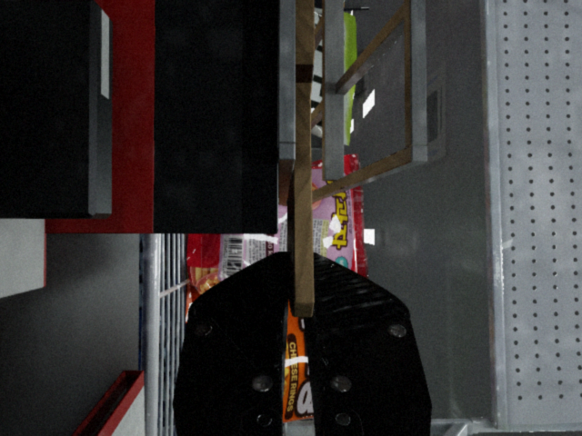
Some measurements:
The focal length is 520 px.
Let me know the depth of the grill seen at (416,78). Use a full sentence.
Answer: Measured from the camera, the grill seen at (416,78) is 12.2 centimeters away.
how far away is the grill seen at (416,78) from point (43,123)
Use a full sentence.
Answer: The real-world distance between point (43,123) and the grill seen at (416,78) is approximately 8.2 centimeters.
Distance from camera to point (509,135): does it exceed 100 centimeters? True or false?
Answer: false
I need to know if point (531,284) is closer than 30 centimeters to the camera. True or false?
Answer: false
